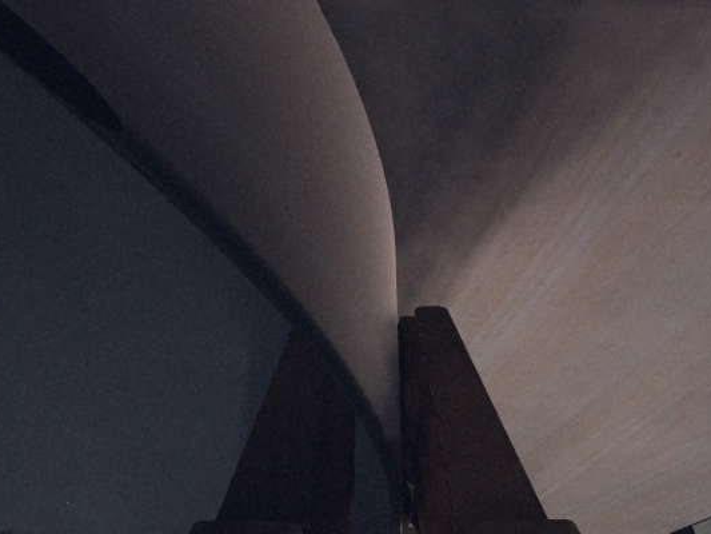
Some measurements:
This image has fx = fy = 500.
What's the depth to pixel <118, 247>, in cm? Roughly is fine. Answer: 6 cm
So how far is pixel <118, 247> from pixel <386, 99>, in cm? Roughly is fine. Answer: 4 cm
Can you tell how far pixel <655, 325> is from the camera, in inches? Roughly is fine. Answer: 4 in
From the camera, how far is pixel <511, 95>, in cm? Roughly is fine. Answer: 7 cm
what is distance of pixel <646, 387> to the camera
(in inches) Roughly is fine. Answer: 5 in
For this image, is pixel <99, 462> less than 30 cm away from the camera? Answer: yes
